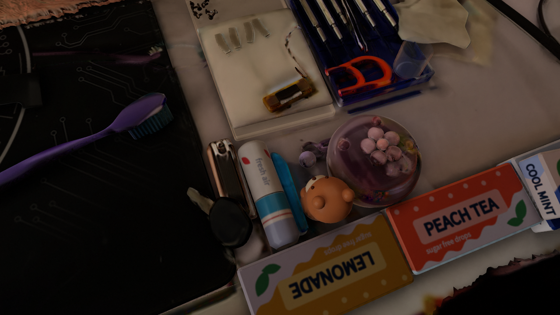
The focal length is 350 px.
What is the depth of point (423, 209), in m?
0.189
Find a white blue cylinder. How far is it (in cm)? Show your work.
Pixel: (250, 160)
Edge pixels: (248, 141), (287, 246)
Span in the image = √((287 - 248)² + (246 - 141)²) = 112 px
Physical span ≈ 6.2 cm
Distance from the camera = focal length × physical span / span in the image = 350 × 6.2 / 112 = 19.4 cm
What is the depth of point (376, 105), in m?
0.232
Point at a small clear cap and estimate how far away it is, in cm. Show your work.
Pixel: (420, 52)
Edge pixels: (399, 51), (426, 64)
Span in the image = √((426 - 399)² + (64 - 51)²) = 30 px
Physical span ≈ 1.9 cm
Distance from the camera = focal length × physical span / span in the image = 350 × 1.9 / 30 = 22.2 cm
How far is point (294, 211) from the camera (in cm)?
19.2
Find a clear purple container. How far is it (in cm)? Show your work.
Pixel: (370, 156)
Edge pixels: (334, 133), (412, 189)
Span in the image = √((412 - 334)² + (189 - 133)²) = 96 px
Physical span ≈ 5.1 cm
Distance from the camera = focal length × physical span / span in the image = 350 × 5.1 / 96 = 18.6 cm
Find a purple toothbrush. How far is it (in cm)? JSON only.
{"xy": [148, 110], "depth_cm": 20.2}
